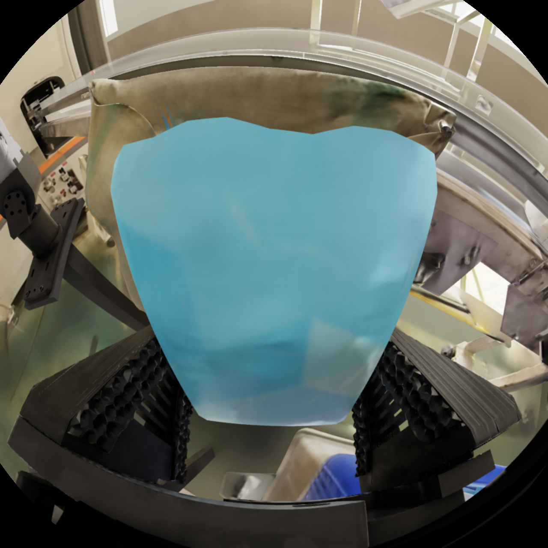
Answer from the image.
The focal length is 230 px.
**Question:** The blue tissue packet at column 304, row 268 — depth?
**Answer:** approximately 42 millimeters

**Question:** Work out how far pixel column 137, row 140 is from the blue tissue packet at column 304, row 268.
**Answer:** approximately 444 millimeters

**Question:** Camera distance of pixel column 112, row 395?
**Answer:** approximately 36 millimeters

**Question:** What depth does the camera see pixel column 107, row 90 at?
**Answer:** approximately 317 millimeters

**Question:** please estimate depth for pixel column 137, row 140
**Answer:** approximately 315 millimeters

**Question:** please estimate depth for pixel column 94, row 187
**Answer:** approximately 334 millimeters

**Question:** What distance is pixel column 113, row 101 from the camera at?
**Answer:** approximately 337 millimeters

